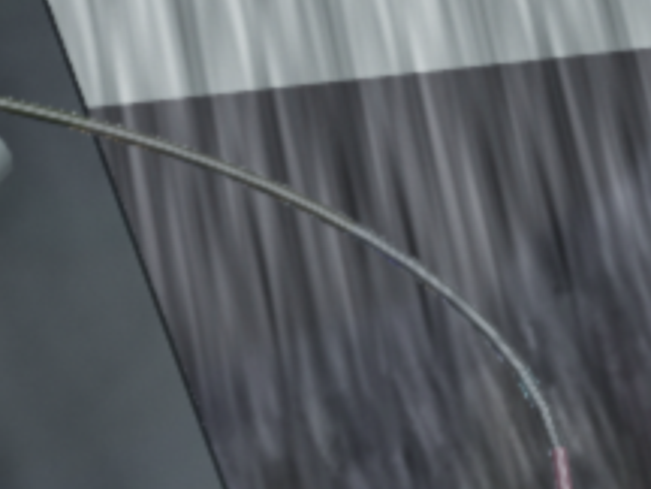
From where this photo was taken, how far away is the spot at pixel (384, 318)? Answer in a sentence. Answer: The range from the camera to the spot at pixel (384, 318) is 1.29 m.
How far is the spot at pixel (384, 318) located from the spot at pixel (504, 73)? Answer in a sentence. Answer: A string stretched from the spot at pixel (384, 318) to the spot at pixel (504, 73) would measure 0.31 m.
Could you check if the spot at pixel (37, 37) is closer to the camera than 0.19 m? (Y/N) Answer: N.
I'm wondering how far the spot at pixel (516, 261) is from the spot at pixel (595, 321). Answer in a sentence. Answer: The vector from the spot at pixel (595, 321) to the spot at pixel (516, 261) has a length of 0.10 m.
